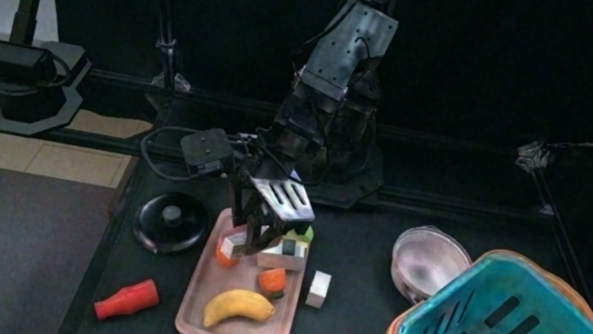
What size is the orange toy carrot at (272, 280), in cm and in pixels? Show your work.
Physical size ≈ 4.1 cm
Edge pixels: (272, 269), (272, 298)
Size in pixels = 298 − 269 = 29 px
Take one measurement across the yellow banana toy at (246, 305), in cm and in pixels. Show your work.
Physical size ≈ 8.7 cm
Edge pixels: (203, 310), (270, 303)
Size in pixels = √((270 − 203)² + (310 − 303)²) = 67 px
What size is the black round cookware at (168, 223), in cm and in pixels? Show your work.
Physical size ≈ 11.4 cm
Edge pixels: (133, 223), (210, 223)
Size in pixels = 210 − 133 = 77 px
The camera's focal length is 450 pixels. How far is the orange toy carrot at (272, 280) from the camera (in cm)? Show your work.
Depth = focal length × physical size ÷ size in pixels = 450 × 4.1 ÷ 29 = 63.6 cm
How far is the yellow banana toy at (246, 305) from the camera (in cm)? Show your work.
Depth = focal length × physical size ÷ size in pixels = 450 × 8.7 ÷ 67 = 58.4 cm
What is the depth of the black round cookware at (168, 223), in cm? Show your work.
Depth = focal length × physical size ÷ size in pixels = 450 × 11.4 ÷ 77 = 66.6 cm
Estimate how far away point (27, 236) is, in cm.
147.6
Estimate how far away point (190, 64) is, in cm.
85.6
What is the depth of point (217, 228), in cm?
68.4
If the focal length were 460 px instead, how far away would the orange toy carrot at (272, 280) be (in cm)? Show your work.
Depth = focal length × physical size ÷ size in pixels = 460 × 4.1 ÷ 29 = 65.0 cm
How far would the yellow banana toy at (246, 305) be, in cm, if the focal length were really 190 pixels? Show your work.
Depth = focal length × physical size ÷ size in pixels = 190 × 8.7 ÷ 67 = 24.7 cm
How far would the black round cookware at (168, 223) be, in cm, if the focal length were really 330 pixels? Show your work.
Depth = focal length × physical size ÷ size in pixels = 330 × 11.4 ÷ 77 = 48.9 cm
